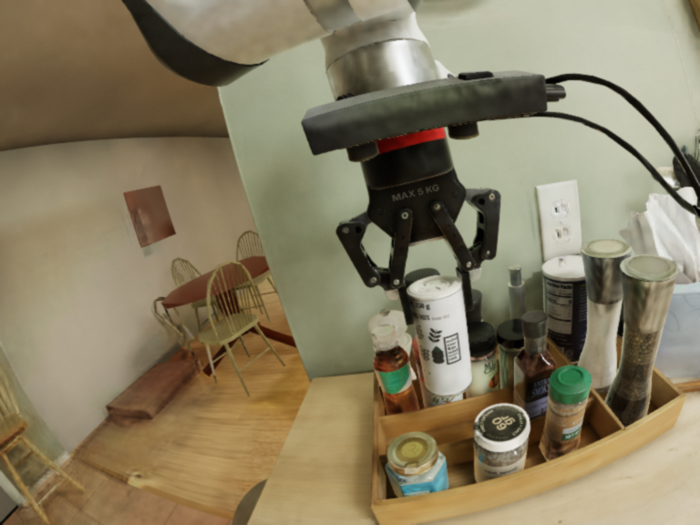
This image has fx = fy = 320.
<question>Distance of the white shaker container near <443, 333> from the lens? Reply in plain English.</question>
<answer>Depth: 26.4 cm.</answer>
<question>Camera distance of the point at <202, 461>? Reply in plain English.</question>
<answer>149.9 cm or so.</answer>
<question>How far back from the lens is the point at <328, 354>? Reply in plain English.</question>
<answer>Looks like 55.4 cm.</answer>
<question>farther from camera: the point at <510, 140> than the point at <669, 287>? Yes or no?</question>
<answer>yes</answer>
